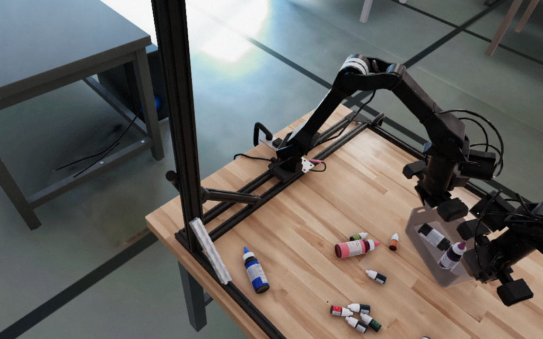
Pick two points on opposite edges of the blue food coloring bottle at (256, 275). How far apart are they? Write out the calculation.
Real span ≈ 8.7 cm
Endpoints: (249, 257), (263, 292)
Span in pixels = √((263 − 249)² + (292 − 257)²) = 38 px
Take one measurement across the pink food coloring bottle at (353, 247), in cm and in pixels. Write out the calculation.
Real span ≈ 8.8 cm
Endpoints: (335, 251), (369, 245)
Span in pixels = √((369 − 335)² + (251 − 245)²) = 35 px
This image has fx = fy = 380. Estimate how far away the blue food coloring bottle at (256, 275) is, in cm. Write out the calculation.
Depth = focal length × real span / span in pixels = 380 × 8.7 / 38 = 87.0 cm
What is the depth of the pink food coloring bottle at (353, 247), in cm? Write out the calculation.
Depth = focal length × real span / span in pixels = 380 × 8.8 / 35 = 95.5 cm
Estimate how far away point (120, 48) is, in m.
1.551
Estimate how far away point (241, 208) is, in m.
1.041
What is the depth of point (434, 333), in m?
0.850
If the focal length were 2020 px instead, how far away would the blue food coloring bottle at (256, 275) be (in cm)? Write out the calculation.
Depth = focal length × real span / span in pixels = 2020 × 8.7 / 38 = 462.5 cm
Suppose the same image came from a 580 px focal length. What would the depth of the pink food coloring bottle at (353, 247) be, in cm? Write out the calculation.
Depth = focal length × real span / span in pixels = 580 × 8.8 / 35 = 145.8 cm
